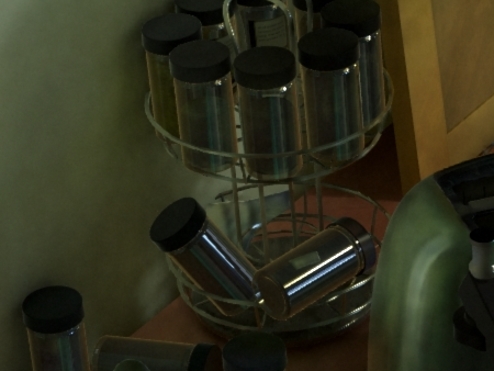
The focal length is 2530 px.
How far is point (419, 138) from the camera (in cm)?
200.9
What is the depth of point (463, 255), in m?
1.629
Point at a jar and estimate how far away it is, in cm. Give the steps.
Position in the image: (53, 338)
Endpoints: (27, 332), (84, 326)
Size in the image = √((84 - 27)² + (332 - 326)²) = 57 px
Real size ≈ 4.0 cm
Depth = focal length · real size / size in the image = 2530 · 4.0 / 57 = 177.5 cm
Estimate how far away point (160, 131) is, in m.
1.810
